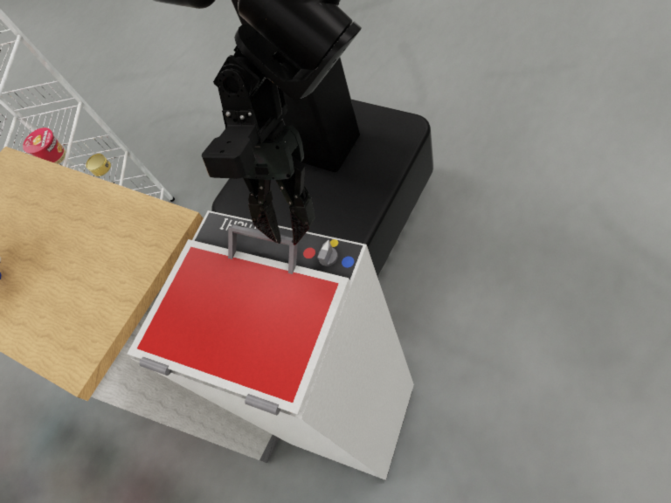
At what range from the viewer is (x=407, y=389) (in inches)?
57.97

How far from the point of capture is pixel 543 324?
1.606 m

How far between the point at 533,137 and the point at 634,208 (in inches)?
17.54

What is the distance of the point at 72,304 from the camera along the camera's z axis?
88.9 cm

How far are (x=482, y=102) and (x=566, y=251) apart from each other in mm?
735

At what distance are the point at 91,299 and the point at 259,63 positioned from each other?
54.5 cm

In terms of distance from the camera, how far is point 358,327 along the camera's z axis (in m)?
0.875

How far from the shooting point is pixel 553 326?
1.596 metres

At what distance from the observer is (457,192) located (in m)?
1.906

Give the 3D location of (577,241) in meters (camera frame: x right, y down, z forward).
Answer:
(0.810, -0.034, 1.712)

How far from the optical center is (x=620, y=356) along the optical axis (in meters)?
1.511

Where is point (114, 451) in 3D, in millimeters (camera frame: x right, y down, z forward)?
(-738, 667, 1713)

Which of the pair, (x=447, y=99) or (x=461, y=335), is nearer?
(x=461, y=335)

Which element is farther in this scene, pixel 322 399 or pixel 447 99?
pixel 447 99

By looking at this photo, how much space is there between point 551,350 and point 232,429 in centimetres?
96.7

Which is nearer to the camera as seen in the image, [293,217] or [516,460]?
[293,217]

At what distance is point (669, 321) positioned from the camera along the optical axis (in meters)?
1.528
